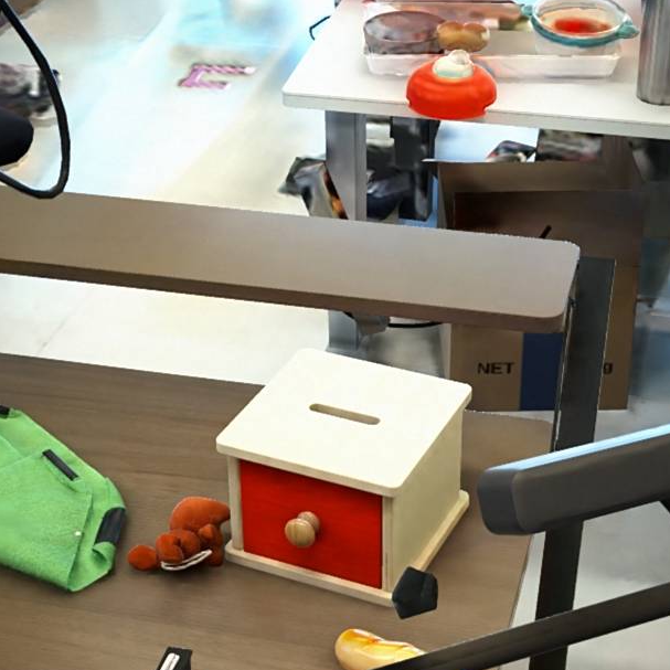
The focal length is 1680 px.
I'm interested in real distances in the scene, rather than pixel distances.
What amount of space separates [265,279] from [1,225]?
0.265m

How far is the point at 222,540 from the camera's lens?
127.9 centimetres

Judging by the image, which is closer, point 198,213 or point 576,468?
point 576,468

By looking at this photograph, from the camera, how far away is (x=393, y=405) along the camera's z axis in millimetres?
1271

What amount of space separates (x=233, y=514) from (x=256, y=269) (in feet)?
0.834

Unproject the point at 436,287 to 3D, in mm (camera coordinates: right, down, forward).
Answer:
(85, -40, 1404)

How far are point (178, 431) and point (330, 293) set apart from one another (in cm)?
18.4

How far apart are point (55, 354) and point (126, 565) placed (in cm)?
169.9

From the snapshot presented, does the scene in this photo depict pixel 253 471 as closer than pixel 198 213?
Yes

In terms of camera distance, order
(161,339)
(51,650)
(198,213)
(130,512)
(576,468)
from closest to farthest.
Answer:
(576,468)
(51,650)
(130,512)
(198,213)
(161,339)

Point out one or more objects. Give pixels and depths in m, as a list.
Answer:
- wooden box [318,431]: 1.242 m
- reddish-brown plush toy [190,525]: 1.273 m

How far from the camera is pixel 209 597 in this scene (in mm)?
1248

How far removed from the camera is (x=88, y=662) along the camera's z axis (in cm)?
118.5

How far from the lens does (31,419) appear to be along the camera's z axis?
146.1 centimetres

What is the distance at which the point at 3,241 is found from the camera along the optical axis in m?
1.485

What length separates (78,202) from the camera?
1.557 m

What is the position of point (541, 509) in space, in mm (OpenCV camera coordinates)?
(88, 74, 713)

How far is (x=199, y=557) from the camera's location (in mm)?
1273
